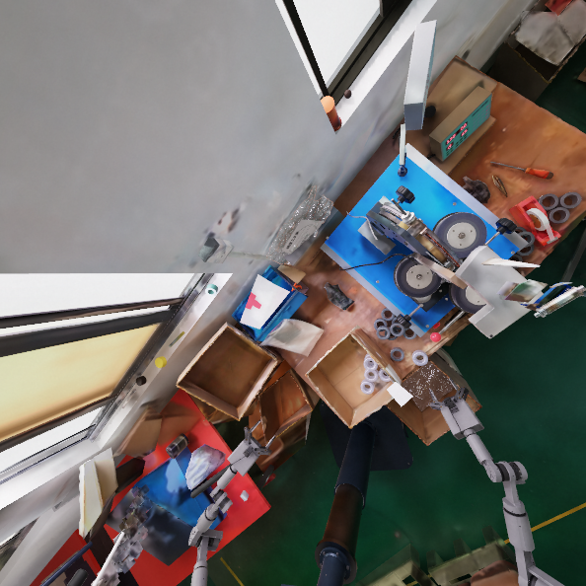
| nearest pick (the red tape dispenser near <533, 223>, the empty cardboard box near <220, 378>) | red tape dispenser |
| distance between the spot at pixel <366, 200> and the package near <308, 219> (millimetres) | 241 |
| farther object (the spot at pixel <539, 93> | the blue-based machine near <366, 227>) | spot at pixel <539, 93> |
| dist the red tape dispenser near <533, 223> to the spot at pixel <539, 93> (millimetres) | 1010 |
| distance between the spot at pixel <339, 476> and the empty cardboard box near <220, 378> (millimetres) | 800 |
